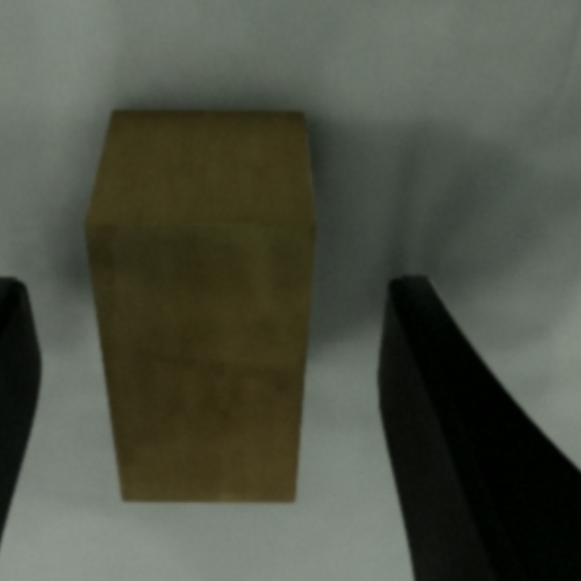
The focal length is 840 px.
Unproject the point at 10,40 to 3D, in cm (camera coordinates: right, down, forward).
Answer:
(-4.0, -3.5, 11.5)

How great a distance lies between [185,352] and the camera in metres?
0.12

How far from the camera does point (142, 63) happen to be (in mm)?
119

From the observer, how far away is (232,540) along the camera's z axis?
20.5 cm

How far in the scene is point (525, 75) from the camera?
123mm

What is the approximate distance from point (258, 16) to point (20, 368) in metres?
0.06

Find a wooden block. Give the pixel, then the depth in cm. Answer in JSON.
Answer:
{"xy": [203, 405], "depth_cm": 12.6}

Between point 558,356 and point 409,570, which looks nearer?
point 558,356

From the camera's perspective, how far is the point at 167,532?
202 mm

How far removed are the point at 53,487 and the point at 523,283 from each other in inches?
4.32

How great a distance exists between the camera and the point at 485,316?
157 mm

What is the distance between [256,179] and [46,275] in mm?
53

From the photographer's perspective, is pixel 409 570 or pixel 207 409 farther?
pixel 409 570

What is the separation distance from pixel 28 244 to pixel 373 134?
61 mm

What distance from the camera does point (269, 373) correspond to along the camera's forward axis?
0.12 m

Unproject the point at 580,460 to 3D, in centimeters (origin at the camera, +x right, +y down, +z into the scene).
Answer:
(6.1, 3.6, 18.7)

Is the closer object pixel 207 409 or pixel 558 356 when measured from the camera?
pixel 207 409

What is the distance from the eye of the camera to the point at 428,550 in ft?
0.38
